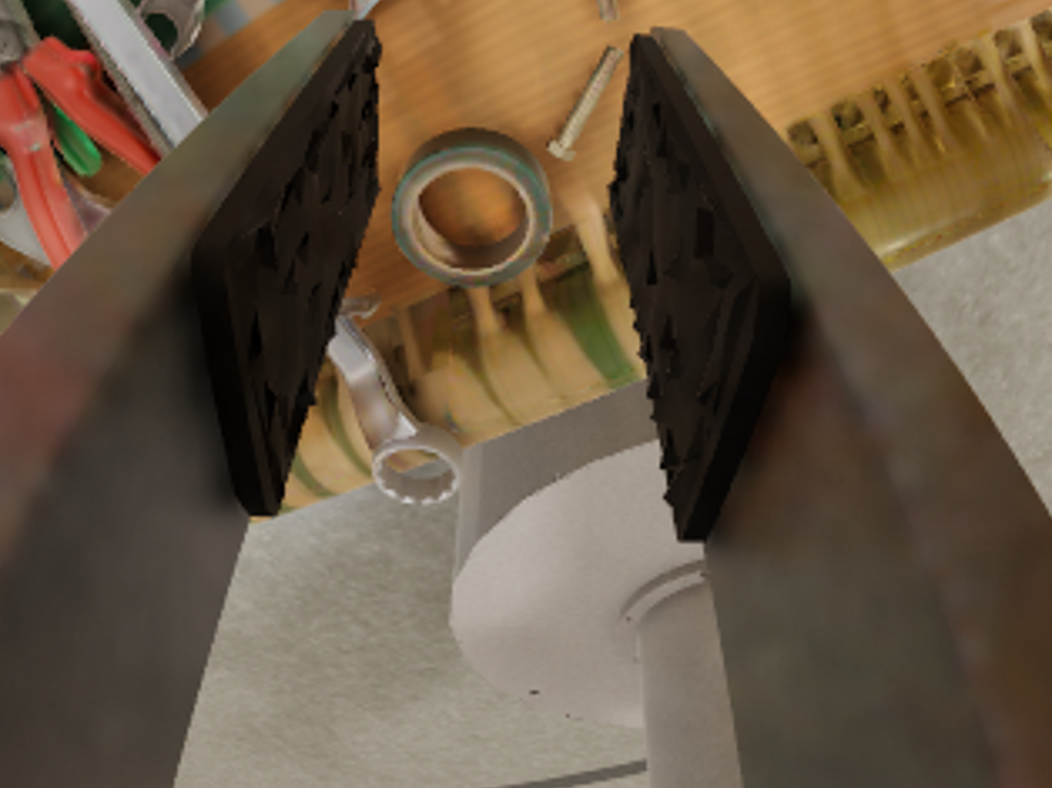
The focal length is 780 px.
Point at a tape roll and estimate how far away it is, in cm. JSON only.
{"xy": [490, 259], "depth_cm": 26.0}
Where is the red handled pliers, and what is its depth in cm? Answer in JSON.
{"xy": [65, 82], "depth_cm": 21.8}
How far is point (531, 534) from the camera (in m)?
0.620
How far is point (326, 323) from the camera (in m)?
0.067
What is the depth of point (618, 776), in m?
1.552
